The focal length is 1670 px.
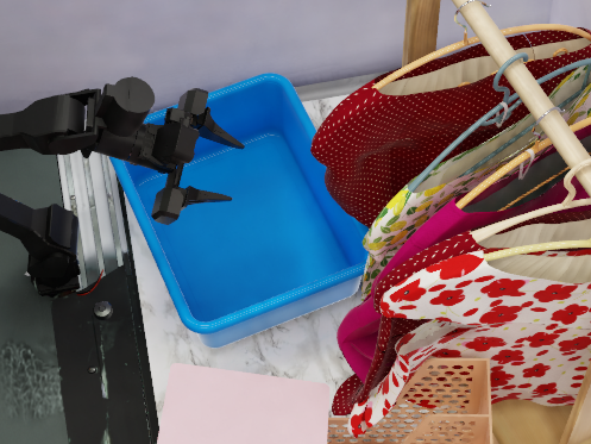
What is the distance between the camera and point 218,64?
8.941ft

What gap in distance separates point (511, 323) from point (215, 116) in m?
0.729

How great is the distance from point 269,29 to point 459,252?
0.754 meters

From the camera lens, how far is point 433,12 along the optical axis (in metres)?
2.320

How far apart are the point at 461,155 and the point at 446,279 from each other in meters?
0.252

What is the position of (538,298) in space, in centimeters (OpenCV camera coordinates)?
(30.2, 9.5, 208.0)

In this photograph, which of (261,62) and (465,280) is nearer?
(465,280)

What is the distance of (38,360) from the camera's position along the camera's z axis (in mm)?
2545

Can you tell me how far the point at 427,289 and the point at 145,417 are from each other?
63.7 centimetres

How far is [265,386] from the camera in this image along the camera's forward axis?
229.9cm

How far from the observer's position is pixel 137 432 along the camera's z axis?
2.472m

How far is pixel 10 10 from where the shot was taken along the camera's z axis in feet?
8.246

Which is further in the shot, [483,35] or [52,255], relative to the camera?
[52,255]

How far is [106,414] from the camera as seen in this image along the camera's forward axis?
2489 mm

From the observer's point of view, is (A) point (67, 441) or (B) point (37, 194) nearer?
(A) point (67, 441)

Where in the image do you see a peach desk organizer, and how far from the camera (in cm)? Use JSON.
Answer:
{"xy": [477, 423], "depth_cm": 218.6}

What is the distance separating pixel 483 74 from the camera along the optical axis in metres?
2.314

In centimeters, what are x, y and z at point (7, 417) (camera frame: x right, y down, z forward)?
(-42.8, 29.0, 249.7)
